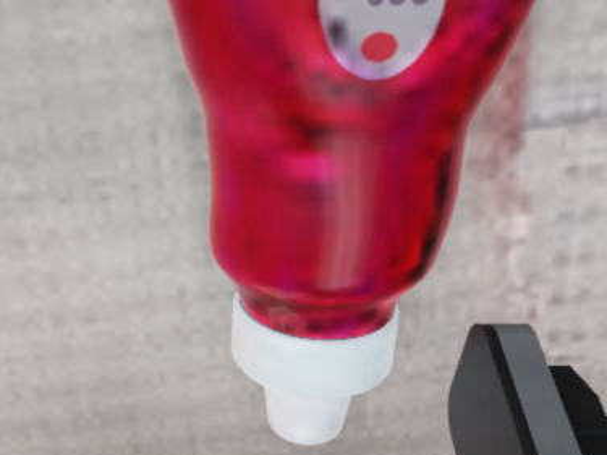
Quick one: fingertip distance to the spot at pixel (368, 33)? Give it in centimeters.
Roughly 6.2 cm
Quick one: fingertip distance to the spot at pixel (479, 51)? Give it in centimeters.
Roughly 7.6 cm
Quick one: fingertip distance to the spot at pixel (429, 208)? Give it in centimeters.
Roughly 6.7 cm
